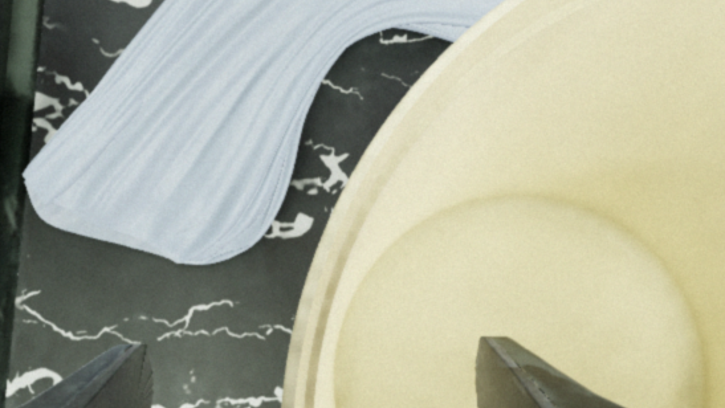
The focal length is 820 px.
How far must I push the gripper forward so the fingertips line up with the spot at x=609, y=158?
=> Close to 0.171 m.
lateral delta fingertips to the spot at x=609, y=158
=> Probably 0.124 m right.
